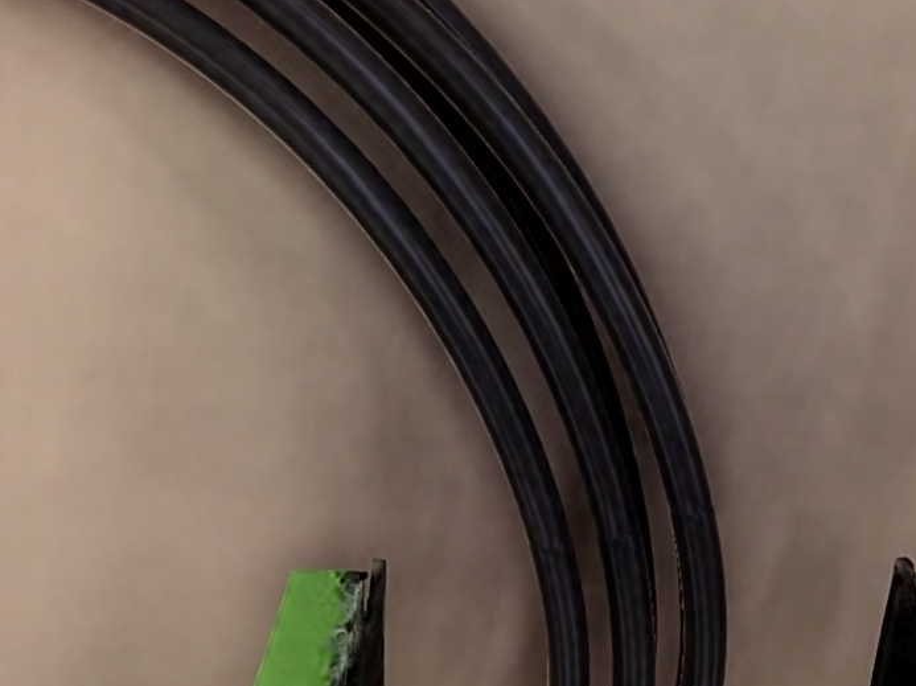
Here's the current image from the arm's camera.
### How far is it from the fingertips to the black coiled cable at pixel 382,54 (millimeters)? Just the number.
66

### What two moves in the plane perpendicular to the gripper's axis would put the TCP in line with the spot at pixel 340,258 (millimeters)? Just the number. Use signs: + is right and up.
-33, 34

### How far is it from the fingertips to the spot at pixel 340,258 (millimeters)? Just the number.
53

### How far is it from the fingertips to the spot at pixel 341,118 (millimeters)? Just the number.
64

